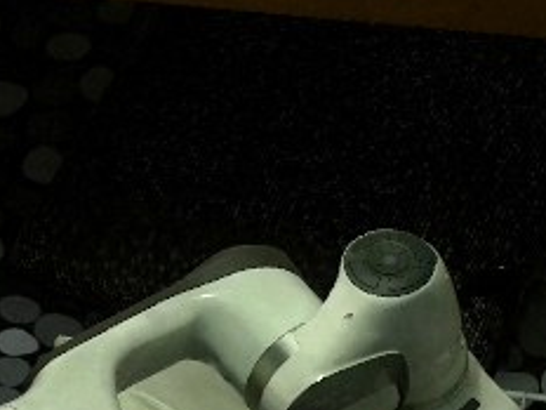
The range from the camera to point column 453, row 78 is 516 cm.
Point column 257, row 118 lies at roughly 513 cm from the camera.
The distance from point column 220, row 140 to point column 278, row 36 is 14 cm.
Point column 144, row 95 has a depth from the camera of 517 cm.
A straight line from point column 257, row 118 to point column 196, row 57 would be 11 cm long.
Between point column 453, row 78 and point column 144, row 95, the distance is 29 cm.
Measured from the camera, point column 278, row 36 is 519 cm away.
